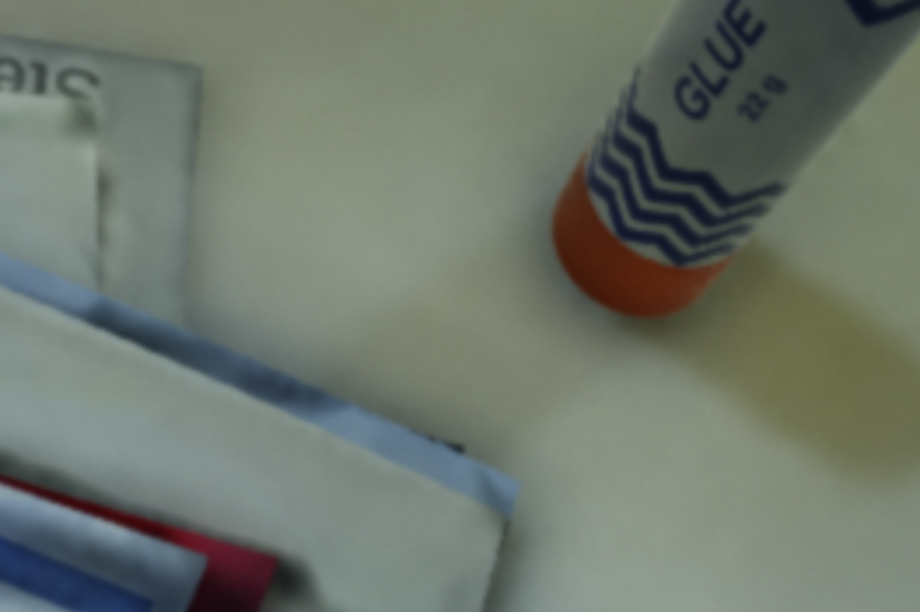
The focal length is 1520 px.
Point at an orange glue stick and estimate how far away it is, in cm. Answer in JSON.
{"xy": [760, 96], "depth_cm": 17.7}
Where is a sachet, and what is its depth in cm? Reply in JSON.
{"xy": [141, 239], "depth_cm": 21.1}
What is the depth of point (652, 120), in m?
0.193
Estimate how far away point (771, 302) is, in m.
0.236
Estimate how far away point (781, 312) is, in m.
0.235
